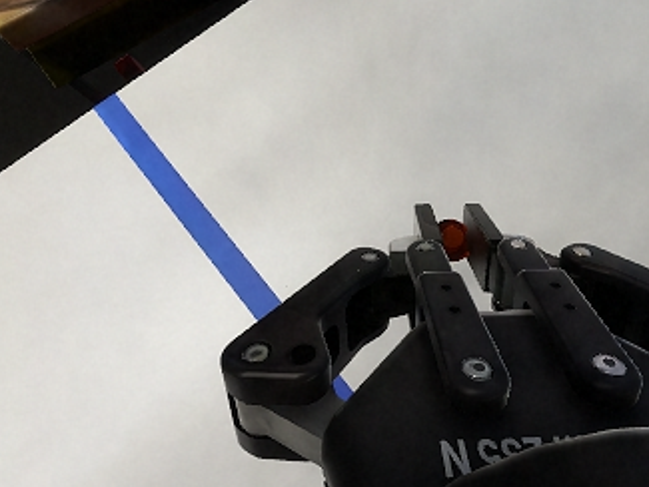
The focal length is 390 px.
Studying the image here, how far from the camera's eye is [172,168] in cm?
36.9

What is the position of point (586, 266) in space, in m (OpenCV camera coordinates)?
(0.079, 0.007, 0.107)

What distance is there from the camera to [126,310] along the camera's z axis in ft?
1.145

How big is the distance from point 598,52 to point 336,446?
0.424 meters

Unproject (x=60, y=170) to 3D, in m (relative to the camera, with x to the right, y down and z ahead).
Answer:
(-0.224, -0.066, 0.385)

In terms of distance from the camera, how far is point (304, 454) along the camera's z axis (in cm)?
8.5

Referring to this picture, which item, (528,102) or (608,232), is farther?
(528,102)

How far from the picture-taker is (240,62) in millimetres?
381

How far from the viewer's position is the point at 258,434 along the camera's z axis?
9.3 cm

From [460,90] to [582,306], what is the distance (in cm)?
30.9

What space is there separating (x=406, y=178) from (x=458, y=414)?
0.281 meters

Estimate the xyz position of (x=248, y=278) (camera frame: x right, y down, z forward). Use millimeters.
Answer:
(-56, 27, 338)

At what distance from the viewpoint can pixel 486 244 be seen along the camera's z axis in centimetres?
13.2

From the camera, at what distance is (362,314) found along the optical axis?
0.127m

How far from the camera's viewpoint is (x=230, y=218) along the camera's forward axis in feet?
1.152

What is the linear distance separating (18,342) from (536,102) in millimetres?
476

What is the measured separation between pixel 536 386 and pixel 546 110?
334mm

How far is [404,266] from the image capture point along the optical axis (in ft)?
0.410

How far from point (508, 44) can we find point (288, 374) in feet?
1.265
